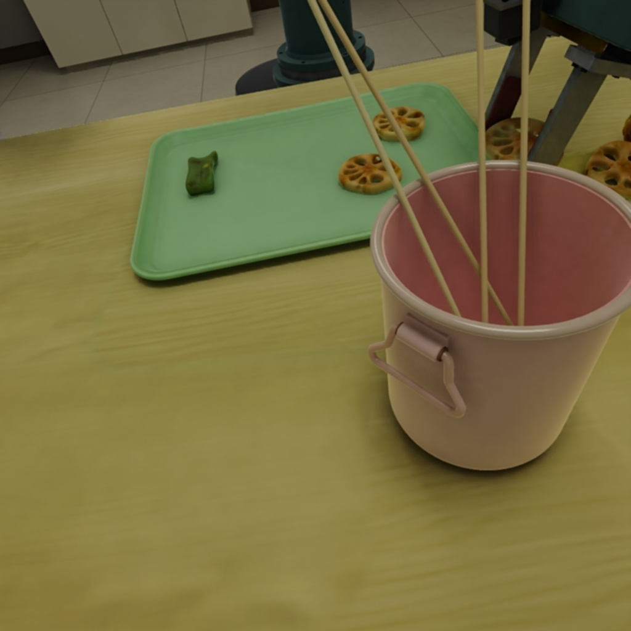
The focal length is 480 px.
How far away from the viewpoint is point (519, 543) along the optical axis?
0.685ft

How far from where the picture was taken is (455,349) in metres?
0.16

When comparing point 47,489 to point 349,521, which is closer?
point 349,521

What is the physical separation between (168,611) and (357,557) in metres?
0.09

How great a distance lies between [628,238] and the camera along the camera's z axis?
17.0 cm

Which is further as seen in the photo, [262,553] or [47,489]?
[47,489]

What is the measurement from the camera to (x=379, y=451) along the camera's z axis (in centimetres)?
24.6

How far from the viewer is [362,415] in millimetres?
261

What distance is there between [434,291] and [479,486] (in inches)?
3.91

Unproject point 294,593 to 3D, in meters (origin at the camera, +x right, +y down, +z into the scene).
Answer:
(-0.009, 0.122, 0.209)

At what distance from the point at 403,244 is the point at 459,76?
0.39 meters

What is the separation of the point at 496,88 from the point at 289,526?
1.018ft

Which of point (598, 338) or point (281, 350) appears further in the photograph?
point (281, 350)

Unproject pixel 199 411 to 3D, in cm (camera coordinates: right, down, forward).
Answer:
(-6.8, 5.6, 27.9)

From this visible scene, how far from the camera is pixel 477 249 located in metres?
0.24

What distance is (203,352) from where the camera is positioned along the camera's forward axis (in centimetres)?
30.8

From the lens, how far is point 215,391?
286 millimetres
